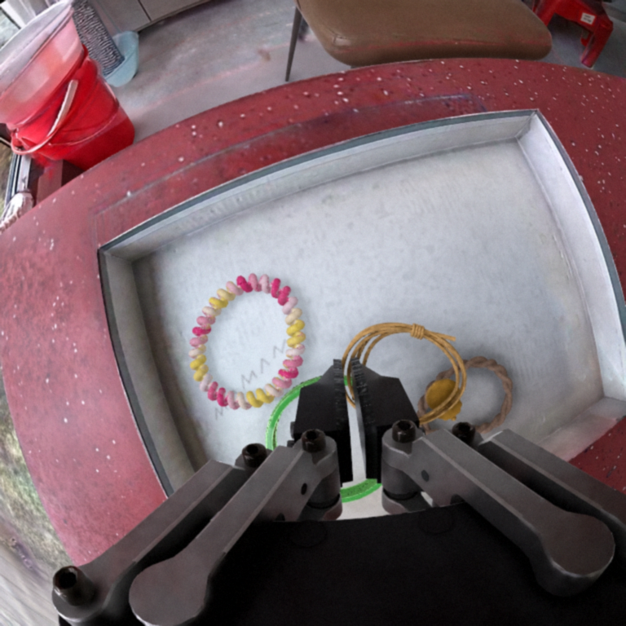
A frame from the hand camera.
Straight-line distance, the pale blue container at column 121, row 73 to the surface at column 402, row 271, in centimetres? approximately 130.9 centimetres
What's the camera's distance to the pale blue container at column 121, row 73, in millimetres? approximately 785 millimetres
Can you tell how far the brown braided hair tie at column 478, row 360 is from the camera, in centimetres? approximately 16.3 centimetres
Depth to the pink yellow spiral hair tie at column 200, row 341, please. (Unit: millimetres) approximately 167 millimetres
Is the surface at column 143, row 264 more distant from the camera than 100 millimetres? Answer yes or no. yes
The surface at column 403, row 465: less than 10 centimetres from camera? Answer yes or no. yes
